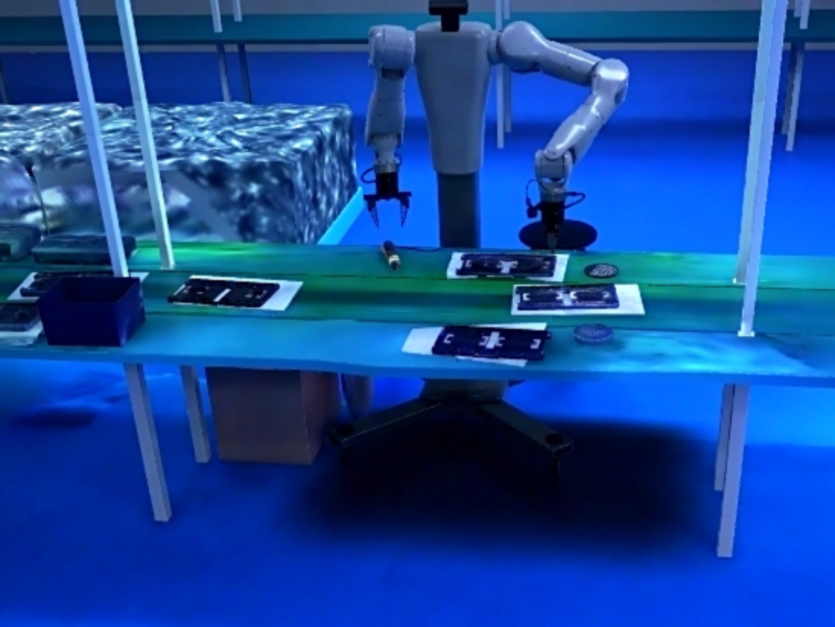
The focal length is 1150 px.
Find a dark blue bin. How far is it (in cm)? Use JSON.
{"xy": [96, 323], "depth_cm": 297.5}
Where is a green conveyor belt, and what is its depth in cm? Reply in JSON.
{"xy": [495, 297], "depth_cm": 321.3}
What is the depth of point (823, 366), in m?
2.767
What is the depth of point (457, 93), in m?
3.358
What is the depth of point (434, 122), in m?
3.419
